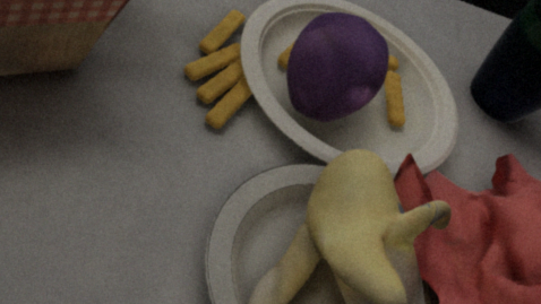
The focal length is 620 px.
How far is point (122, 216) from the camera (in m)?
0.35
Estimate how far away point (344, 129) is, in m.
0.45
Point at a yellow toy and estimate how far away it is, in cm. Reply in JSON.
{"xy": [346, 235], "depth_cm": 32.3}
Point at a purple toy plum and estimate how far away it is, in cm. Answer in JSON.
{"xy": [316, 70], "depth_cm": 40.1}
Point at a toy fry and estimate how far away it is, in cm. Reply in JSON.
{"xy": [394, 115], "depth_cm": 46.7}
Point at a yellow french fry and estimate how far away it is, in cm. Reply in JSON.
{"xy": [211, 118], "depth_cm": 40.2}
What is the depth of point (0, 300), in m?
0.30
